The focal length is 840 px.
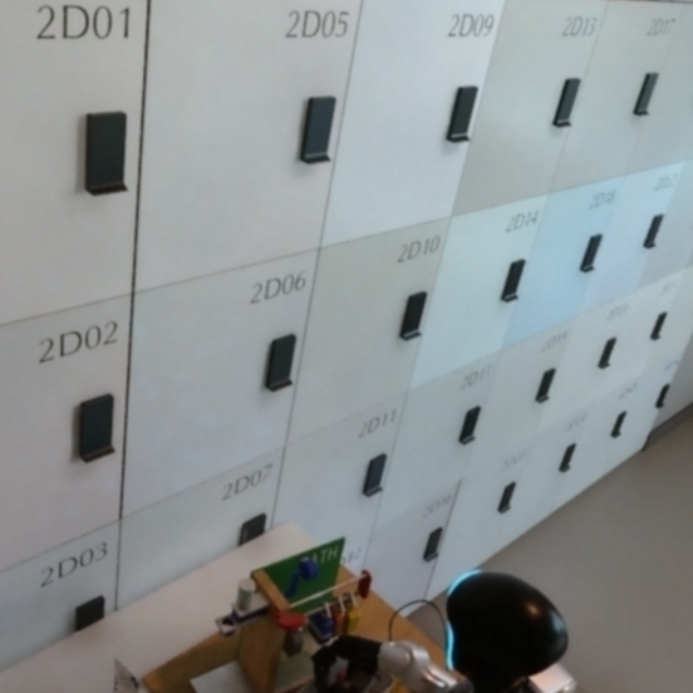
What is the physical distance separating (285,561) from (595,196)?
4.319 feet

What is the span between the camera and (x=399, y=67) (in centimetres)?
141.6

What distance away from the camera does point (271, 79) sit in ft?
4.033

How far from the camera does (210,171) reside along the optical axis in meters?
1.227

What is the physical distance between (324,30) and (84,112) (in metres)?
0.407

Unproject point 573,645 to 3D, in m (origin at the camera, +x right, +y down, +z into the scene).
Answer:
(0.715, 0.945, 2.684)

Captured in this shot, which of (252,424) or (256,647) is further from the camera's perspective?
(252,424)

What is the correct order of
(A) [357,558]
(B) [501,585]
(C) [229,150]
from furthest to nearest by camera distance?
(A) [357,558]
(C) [229,150]
(B) [501,585]

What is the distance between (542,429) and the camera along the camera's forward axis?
2722 mm

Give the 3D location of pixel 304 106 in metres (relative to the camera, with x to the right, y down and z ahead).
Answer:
(-0.065, -0.371, 1.301)

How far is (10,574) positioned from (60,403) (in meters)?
0.308

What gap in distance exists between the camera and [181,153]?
1175mm

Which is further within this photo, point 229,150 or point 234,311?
point 234,311

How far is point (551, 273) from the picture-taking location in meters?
2.220

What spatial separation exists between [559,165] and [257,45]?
39.62 inches

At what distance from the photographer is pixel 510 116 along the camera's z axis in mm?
1728

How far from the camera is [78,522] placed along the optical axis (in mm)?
1375
